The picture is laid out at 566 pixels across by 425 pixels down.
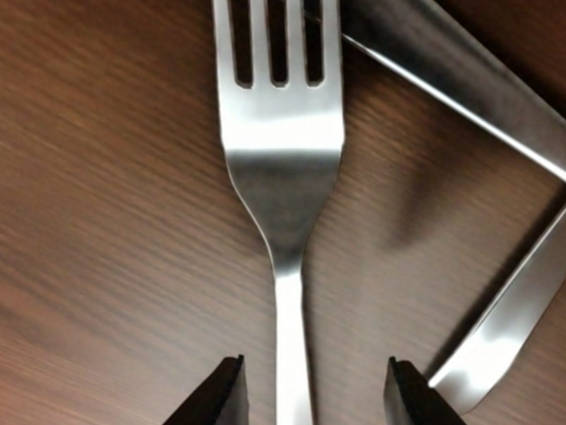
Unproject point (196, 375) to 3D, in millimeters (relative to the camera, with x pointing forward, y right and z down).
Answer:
(132, -25, 47)

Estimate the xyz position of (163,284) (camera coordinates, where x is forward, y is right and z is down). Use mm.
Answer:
(120, -31, 19)

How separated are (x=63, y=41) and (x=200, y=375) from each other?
0.09 m

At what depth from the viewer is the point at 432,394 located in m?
0.08

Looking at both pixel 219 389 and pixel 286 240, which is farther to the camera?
pixel 286 240

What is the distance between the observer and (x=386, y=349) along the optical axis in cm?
12.6

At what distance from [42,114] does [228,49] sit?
47 millimetres

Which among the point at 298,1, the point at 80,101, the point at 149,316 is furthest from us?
the point at 149,316

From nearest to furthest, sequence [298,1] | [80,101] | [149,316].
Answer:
[298,1]
[80,101]
[149,316]

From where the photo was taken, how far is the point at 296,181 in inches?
4.05

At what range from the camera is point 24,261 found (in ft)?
0.39

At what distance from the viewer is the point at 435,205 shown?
0.11 m

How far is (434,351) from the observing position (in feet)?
0.41

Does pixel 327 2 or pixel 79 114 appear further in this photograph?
pixel 79 114

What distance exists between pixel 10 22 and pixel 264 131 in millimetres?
56

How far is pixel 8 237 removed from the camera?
0.12 meters

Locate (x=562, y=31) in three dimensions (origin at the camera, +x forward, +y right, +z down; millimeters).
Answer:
(91, 57, -37)

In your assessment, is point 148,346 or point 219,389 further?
point 148,346

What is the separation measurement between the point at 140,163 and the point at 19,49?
3.3cm

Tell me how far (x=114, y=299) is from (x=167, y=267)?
0.02 m

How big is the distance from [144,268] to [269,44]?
65 millimetres

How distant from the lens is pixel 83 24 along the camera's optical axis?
0.10m

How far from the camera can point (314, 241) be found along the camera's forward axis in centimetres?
11.3
